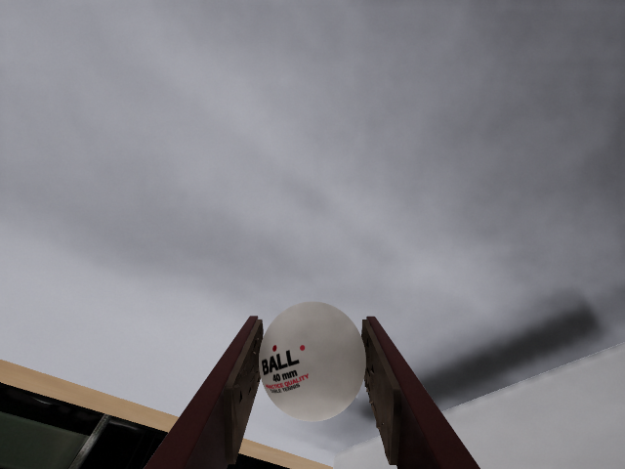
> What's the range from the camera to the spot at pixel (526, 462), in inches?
Its depth is about 5.5 inches.
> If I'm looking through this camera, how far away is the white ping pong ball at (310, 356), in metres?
Its depth is about 0.076 metres.
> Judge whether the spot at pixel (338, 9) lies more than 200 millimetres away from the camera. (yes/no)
no
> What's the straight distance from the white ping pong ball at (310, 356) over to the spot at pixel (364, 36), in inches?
Just about 5.0 inches.
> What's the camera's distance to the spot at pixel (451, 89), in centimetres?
Somewhere near 11.5 centimetres.
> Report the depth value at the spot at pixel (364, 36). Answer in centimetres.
Its depth is about 10.5 centimetres.
